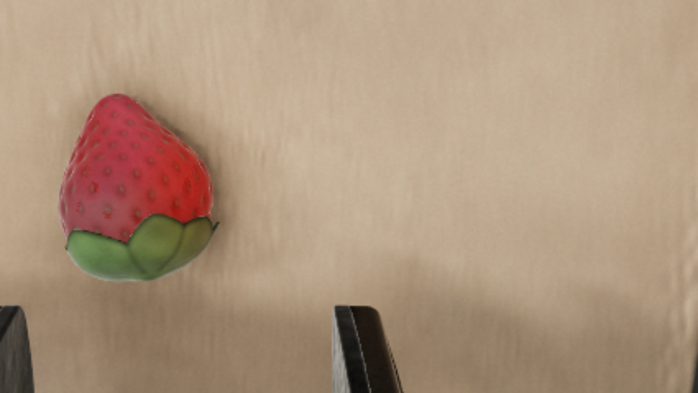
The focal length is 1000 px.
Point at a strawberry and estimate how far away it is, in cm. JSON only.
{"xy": [165, 204], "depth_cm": 19.2}
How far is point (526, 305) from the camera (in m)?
0.184
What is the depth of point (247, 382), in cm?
22.2
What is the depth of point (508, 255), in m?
0.184
